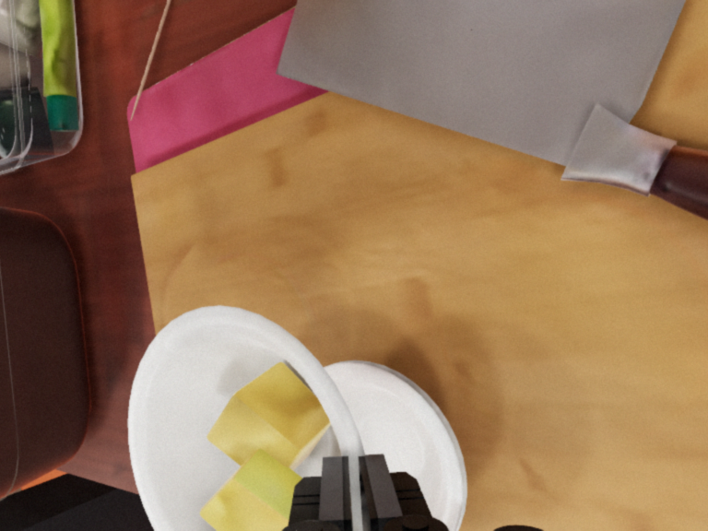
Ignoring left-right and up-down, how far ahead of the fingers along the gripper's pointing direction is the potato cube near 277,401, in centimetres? 3.0 centimetres
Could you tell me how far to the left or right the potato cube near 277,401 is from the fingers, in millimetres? Left: 22 millimetres
